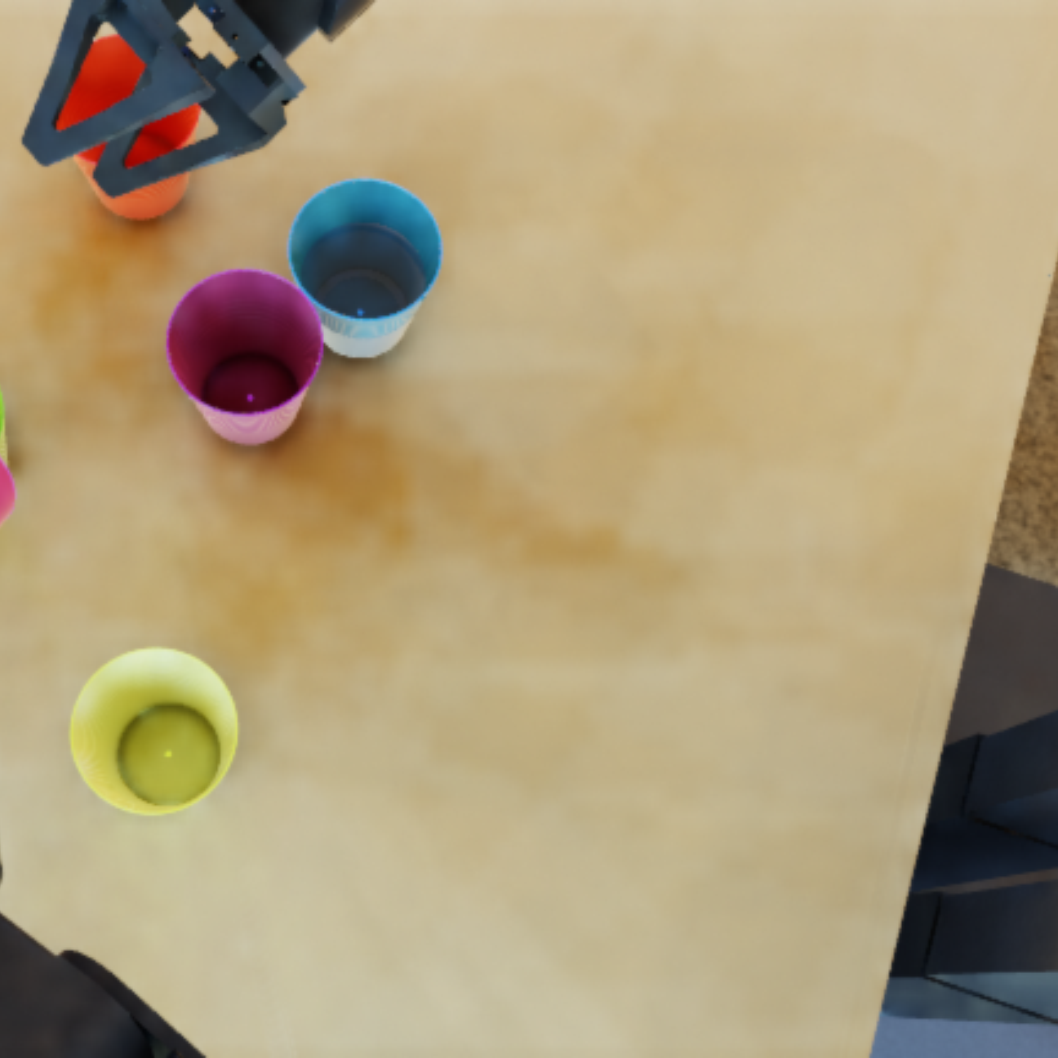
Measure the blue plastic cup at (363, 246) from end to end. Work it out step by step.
True size ≈ 8.5 cm
Opposite edges: (334, 184), (404, 332)
Size in pixels = sqrt((404 - 334)^2 + (332 - 184)^2) = 164 px
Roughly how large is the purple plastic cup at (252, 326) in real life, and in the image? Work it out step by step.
True size ≈ 8.5 cm
Opposite edges: (205, 421), (279, 274)
Size in pixels = sqrt((279 - 205)^2 + (421 - 274)^2) = 165 px
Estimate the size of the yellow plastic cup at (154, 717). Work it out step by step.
True size ≈ 8.3 cm
Opposite edges: (154, 646), (154, 815)
Size in pixels = 815 - 646 = 169 px
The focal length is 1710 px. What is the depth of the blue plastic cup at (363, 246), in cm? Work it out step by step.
Depth = focal length * true size / size in pixels = 1710 * 8.5 / 164 = 88.6 cm
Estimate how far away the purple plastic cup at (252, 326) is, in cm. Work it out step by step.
Depth = focal length * true size / size in pixels = 1710 * 8.5 / 165 = 88.1 cm
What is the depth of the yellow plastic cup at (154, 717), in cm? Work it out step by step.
Depth = focal length * true size / size in pixels = 1710 * 8.3 / 169 = 84.0 cm
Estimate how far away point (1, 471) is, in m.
0.706
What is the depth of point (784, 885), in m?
0.844
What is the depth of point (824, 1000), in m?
0.830
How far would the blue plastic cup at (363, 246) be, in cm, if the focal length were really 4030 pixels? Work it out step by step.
Depth = focal length * true size / size in pixels = 4030 * 8.5 / 164 = 208.9 cm
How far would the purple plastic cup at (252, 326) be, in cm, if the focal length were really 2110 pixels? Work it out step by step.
Depth = focal length * true size / size in pixels = 2110 * 8.5 / 165 = 108.7 cm
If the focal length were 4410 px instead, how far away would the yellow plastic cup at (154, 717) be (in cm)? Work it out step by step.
Depth = focal length * true size / size in pixels = 4410 * 8.3 / 169 = 216.6 cm
